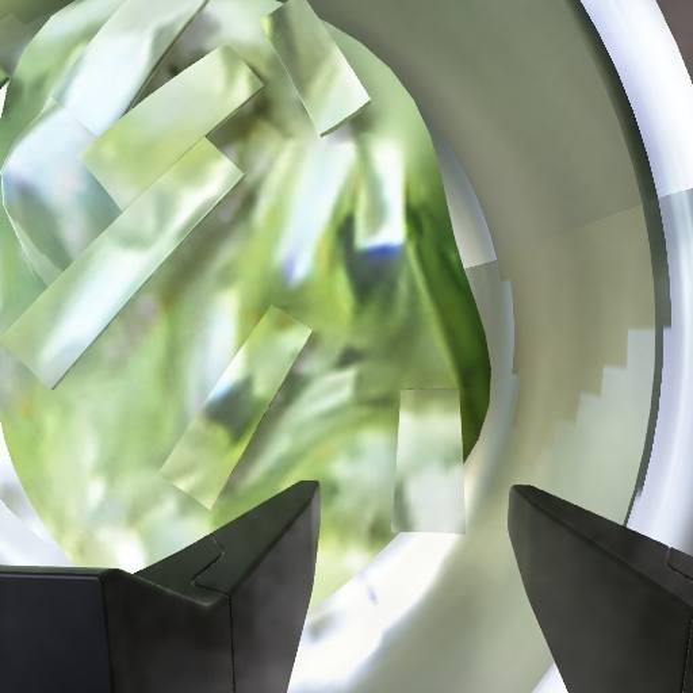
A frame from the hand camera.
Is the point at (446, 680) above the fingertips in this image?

No

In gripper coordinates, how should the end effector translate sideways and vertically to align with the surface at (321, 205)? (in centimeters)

2.7 cm left / 7.1 cm up

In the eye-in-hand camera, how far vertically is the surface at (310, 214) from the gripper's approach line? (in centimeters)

6.7 cm up

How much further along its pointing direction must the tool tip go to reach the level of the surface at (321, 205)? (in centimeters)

Around 7.9 cm

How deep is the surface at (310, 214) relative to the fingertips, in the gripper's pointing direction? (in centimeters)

Around 7.7 cm

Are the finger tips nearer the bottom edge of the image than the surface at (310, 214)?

Yes

